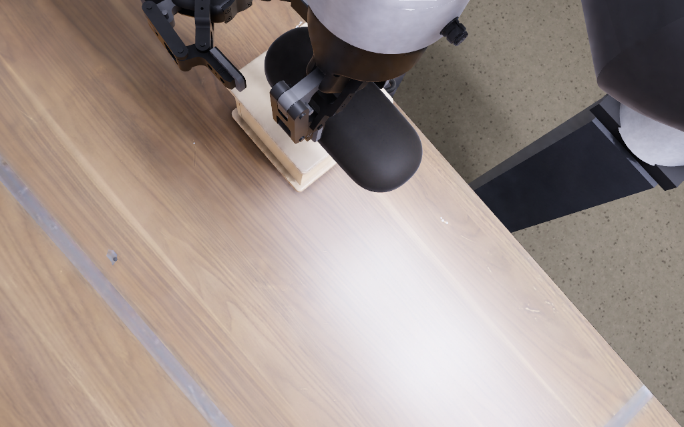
<question>Could you estimate how far the spot at pixel 524,230 is from the camera?</question>
<answer>1.664 metres</answer>
<question>Tell me how far into the scene the spot at pixel 211,31 sits, measured from the camera.</question>
<answer>0.434 metres</answer>
<question>distance camera the spot at pixel 273,123</question>
<answer>0.601 metres</answer>
<question>At what distance from the camera does the spot at pixel 345,297 appear?</question>
<answer>0.685 metres</answer>
<question>Could you check which is nearer to the camera, the spot at pixel 679,214 or the spot at pixel 288,254?</question>
<answer>the spot at pixel 288,254</answer>
